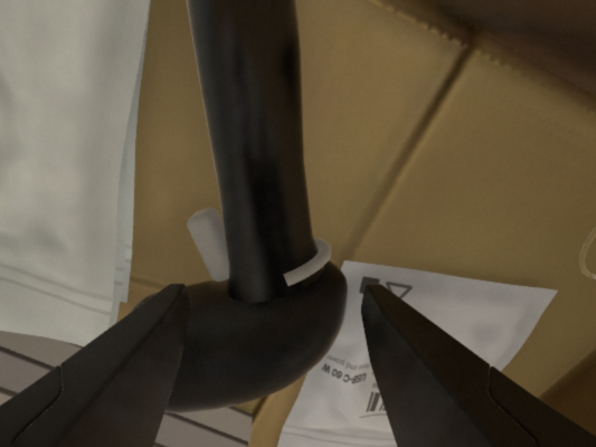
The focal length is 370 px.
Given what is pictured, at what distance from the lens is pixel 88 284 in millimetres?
137

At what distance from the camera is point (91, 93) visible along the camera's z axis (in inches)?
3.99

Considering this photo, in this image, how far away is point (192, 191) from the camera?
0.16 metres

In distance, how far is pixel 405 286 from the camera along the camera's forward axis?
0.577ft

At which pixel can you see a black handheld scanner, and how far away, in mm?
(268,244), 125 mm

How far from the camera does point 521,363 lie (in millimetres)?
220

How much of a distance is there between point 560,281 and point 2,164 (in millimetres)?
237

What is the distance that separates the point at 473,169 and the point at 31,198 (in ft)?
0.53

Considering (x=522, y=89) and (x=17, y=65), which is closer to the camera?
(x=17, y=65)

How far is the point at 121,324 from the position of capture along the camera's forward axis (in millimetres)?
73

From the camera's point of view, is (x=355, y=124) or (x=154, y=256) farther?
(x=154, y=256)

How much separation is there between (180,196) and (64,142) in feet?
0.19

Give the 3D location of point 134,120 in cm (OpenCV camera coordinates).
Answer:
(-5.9, -3.8, 13.2)

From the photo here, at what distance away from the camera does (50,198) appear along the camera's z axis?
114 mm

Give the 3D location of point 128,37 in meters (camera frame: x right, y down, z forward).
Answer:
(-0.046, -0.051, 0.099)

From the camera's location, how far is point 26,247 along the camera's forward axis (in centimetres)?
12.8

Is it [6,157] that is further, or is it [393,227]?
[393,227]

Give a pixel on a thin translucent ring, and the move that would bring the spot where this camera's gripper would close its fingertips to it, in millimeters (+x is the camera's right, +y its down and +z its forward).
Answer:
(583, 255), offset (134, -4, 78)

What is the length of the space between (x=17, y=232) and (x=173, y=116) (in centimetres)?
6.8
